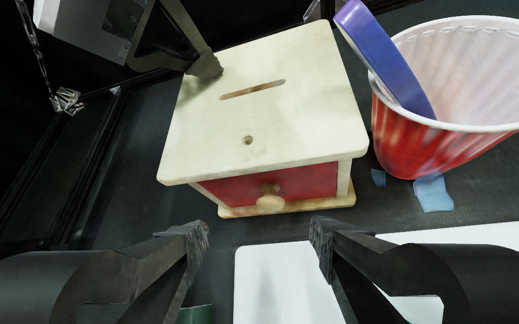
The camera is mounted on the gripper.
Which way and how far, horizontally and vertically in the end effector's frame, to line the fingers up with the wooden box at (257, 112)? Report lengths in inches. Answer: Move 0.1 inches left and 2.9 inches up.
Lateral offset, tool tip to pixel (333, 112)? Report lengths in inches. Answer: Roughly 1.9 inches right.
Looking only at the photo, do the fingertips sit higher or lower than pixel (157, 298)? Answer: In the photo, the fingertips appear higher than pixel (157, 298).
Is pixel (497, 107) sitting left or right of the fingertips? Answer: I'd say right.
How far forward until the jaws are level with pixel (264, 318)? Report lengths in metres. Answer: 0.055 metres more.
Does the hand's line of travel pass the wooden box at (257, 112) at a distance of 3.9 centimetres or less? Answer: no
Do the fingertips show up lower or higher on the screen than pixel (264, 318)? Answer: In the image, the fingertips appear higher than pixel (264, 318).
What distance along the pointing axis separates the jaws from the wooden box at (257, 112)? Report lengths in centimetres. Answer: 5.0 centimetres in the pointing direction.
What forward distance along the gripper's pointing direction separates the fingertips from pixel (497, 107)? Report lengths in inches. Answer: Close to 1.7 inches.
